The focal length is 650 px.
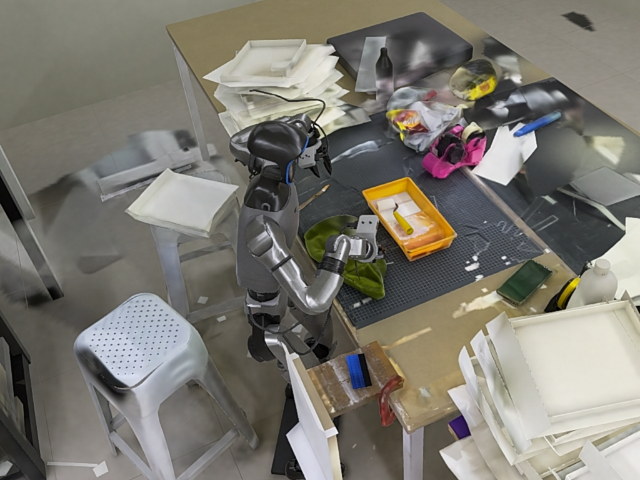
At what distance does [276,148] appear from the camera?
1489 mm

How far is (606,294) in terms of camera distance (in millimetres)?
1456

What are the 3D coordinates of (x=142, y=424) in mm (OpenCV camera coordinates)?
(-516, 535, 1899)

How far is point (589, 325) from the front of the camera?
1.379 m

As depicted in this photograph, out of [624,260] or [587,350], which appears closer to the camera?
[587,350]

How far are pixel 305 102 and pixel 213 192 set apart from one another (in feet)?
1.630

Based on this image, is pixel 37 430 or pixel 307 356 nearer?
pixel 307 356

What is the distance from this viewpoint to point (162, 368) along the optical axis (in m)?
1.850

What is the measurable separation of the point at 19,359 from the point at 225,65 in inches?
56.81

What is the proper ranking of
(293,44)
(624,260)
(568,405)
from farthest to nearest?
1. (293,44)
2. (624,260)
3. (568,405)

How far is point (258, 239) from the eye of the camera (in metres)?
1.521

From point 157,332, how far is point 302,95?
35.81 inches

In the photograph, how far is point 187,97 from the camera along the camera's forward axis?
3.390m

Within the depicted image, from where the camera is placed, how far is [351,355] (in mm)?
1597

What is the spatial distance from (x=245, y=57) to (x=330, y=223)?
0.752 meters

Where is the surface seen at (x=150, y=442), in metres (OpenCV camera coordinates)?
(-0.507, 0.604, 1.954)

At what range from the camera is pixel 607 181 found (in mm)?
2022

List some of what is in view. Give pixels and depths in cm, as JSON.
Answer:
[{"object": "yellow snack packet", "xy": [479, 79], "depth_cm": 245.9}, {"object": "white box", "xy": [549, 382], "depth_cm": 130.5}, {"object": "grey plastic stool", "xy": [131, 334], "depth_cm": 194.2}, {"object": "brown wooden board", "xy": [342, 396], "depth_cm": 151.9}]
